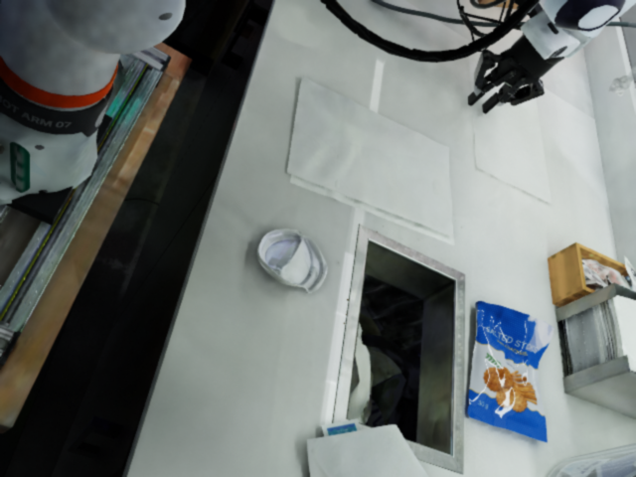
The 3D distance between the power cord at pixel (x=449, y=19) and the white paper sheet at pixel (x=400, y=181) comes to 40.6cm.
The camera sees the blue snack bag at pixel (x=507, y=335) at a depth of 86.0cm.
The depth at the power cord at pixel (x=449, y=19) is 114.1cm.
Along the camera's viewing axis, the metal napkin holder at pixel (x=605, y=385) is 85.7cm out.
